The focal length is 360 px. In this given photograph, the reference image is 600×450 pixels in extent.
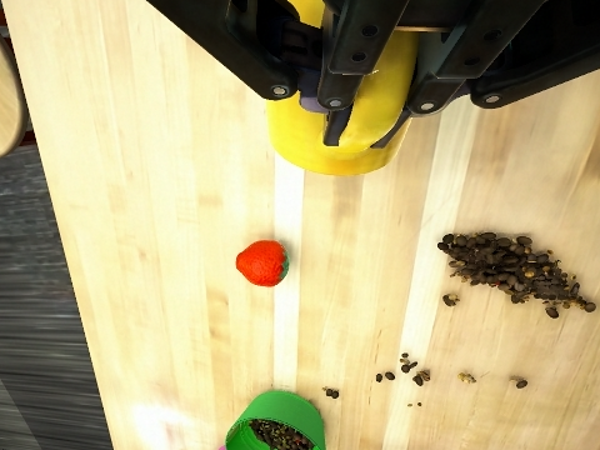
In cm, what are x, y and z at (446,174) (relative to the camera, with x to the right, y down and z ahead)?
(11.8, -4.1, 29.9)

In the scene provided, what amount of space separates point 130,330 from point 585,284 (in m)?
0.475

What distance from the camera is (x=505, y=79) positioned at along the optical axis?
0.108 m

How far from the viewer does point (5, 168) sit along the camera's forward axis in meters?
1.579

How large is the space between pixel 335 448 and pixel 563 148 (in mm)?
402

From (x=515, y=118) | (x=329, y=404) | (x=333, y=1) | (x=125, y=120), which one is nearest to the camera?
(x=333, y=1)

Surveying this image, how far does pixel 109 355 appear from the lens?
0.467 metres

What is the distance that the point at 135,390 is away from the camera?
0.484 meters

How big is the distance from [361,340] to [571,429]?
0.219 metres

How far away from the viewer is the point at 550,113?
0.884 ft

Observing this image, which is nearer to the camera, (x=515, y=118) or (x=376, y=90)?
(x=376, y=90)

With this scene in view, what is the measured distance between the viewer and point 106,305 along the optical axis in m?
0.433

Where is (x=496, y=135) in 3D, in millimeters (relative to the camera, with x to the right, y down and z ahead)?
(149, -68, 281)

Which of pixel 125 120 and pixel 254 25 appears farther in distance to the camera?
pixel 125 120

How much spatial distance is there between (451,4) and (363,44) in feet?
0.067

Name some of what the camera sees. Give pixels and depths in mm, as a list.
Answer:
- spilt beans (493, 248): 301 mm
- red toy (261, 265): 317 mm
- green bowl (306, 421): 391 mm

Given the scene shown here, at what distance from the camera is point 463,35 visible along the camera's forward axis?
0.273 feet

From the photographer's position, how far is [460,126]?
28.4cm
